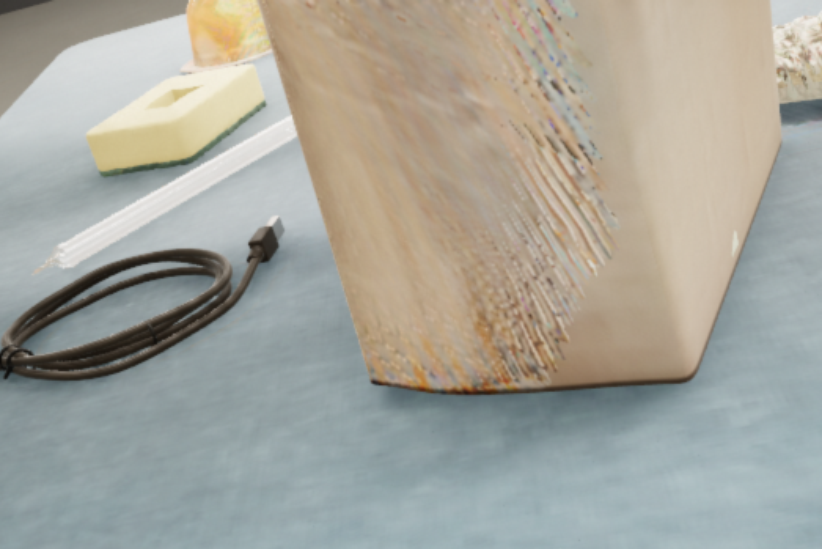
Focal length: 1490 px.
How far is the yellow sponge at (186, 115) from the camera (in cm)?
99.3
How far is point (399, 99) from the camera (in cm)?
47.6
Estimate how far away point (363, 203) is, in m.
0.503
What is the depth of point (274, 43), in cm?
48.8
